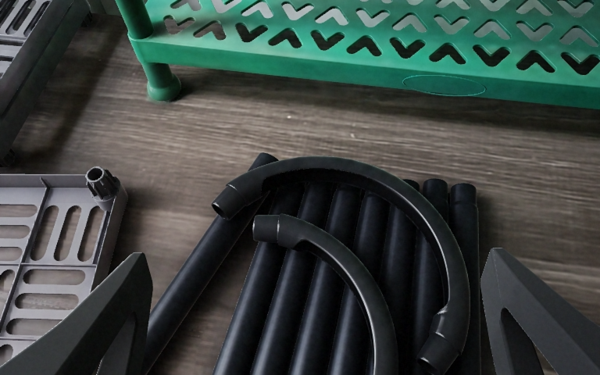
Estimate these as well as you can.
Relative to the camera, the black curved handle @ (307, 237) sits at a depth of 36 cm.
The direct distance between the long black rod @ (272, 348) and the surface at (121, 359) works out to 23 cm.
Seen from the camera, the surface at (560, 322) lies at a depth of 10 cm.
